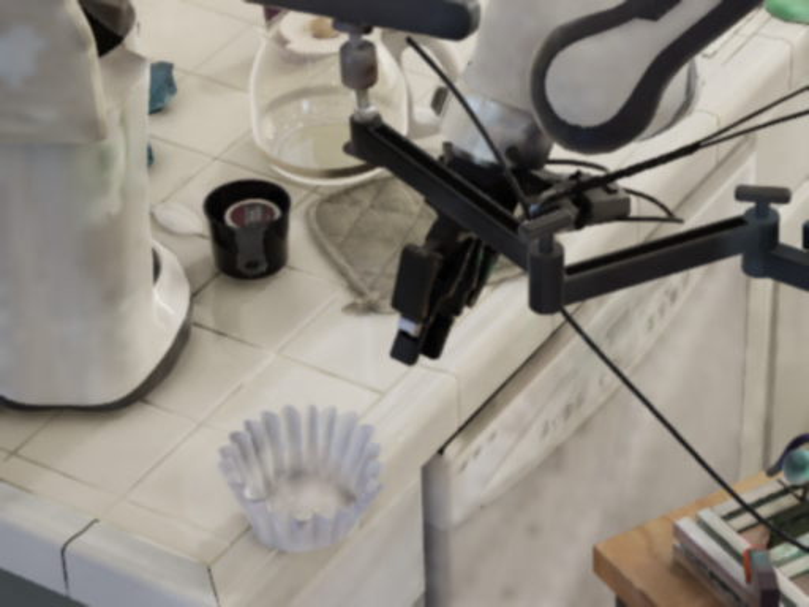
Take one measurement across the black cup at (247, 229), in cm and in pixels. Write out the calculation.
Actual size ≈ 7.2 cm
Edge pixels: (207, 229), (289, 229)
Size in the image = 289 − 207 = 82 px
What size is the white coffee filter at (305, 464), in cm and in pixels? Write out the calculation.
Actual size ≈ 11.5 cm
Edge pixels: (277, 414), (347, 537)
Size in the image = √((347 − 277)² + (537 − 414)²) = 142 px
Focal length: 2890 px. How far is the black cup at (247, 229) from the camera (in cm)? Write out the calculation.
Distance = focal length × actual size / size in the image = 2890 × 7.2 / 82 = 253.8 cm
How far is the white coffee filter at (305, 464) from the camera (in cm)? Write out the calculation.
Distance = focal length × actual size / size in the image = 2890 × 11.5 / 142 = 234.0 cm
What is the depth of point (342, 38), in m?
2.625
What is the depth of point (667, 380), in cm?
283.4
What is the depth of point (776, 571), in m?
2.426
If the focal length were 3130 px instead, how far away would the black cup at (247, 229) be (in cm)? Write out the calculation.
Distance = focal length × actual size / size in the image = 3130 × 7.2 / 82 = 274.8 cm
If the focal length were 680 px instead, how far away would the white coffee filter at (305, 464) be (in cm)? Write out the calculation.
Distance = focal length × actual size / size in the image = 680 × 11.5 / 142 = 55.1 cm
